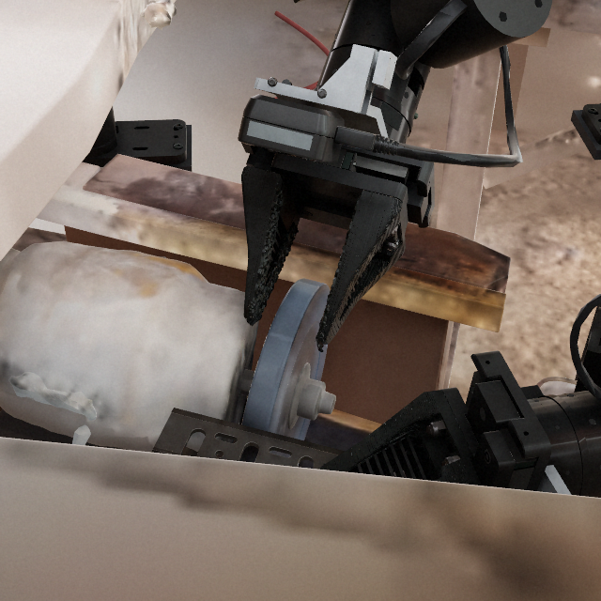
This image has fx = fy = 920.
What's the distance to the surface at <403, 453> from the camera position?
0.452 m.
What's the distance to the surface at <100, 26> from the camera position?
0.276 m.
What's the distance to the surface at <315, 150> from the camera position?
0.408 m.
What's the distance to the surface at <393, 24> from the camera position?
0.473 m.
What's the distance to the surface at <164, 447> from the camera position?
0.456 m.
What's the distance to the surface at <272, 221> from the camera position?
0.472 m.
